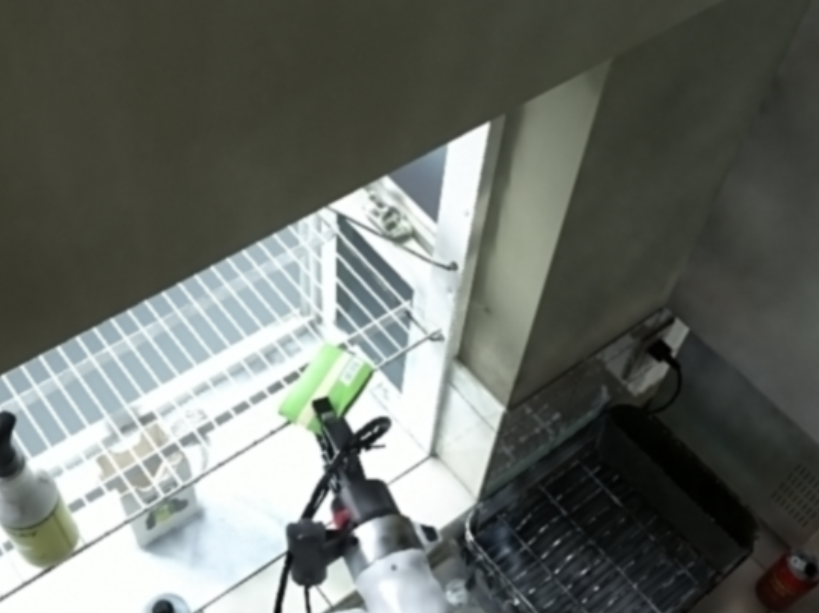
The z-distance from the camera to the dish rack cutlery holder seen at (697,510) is 1.5m.
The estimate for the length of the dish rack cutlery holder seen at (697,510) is 0.3m.
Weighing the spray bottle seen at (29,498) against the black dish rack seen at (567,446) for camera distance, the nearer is the spray bottle.
